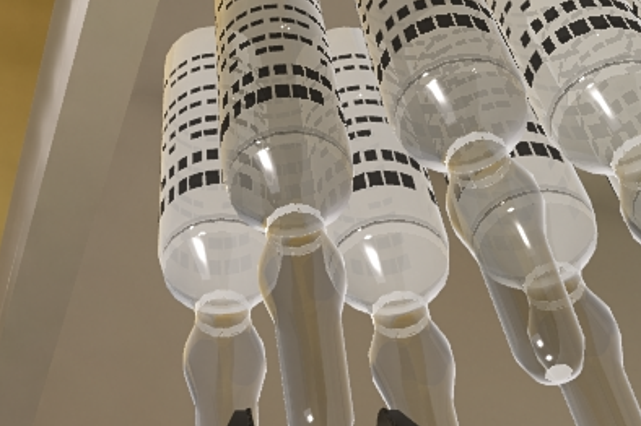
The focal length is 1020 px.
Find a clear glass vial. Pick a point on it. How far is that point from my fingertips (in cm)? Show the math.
Where the fingertips would meet: at (311, 425), depth ≈ 10.6 cm
Clear glass vial: at (303, 171), depth ≈ 12.8 cm
Ahead = object depth - fingertip depth = 12.8 - 10.6 = 2.2 cm
Right of the fingertips ≈ 0.2 cm
Down from the fingertips ≈ -2.4 cm
Distance = √(ahead² + right² + down²) = √(2.2² + 0.2² + (-2.4)²) = 3.3 cm
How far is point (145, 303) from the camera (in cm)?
14.6
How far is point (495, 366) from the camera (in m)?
0.156
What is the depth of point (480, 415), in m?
0.147
